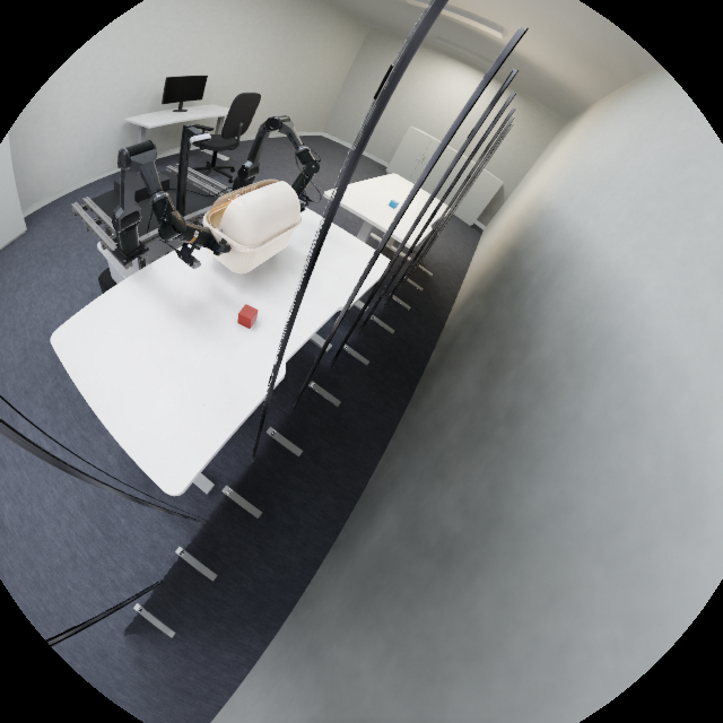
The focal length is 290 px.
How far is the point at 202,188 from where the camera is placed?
3.812ft

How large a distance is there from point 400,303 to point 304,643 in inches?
96.99

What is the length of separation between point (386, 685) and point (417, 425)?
3.972 ft

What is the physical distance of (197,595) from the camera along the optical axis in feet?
2.822

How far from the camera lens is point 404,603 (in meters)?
0.520

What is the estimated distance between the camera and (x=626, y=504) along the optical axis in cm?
25.3

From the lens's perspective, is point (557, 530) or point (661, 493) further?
point (557, 530)

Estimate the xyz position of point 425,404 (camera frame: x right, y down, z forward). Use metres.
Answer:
(0.354, 0.241, 1.576)

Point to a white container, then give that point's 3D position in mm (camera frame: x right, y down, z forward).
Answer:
(261, 231), at (-316, -412, 818)

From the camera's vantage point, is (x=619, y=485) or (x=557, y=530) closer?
(x=619, y=485)

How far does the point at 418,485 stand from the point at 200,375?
2.647 ft

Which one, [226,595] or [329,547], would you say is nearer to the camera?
[226,595]

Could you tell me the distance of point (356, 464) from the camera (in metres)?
1.567

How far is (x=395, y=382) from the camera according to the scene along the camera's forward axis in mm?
2015

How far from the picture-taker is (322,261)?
1225 millimetres

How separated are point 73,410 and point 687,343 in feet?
7.387

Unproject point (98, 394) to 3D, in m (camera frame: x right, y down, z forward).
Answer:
(-0.721, 0.092, 0.565)

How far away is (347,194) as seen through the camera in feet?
5.767
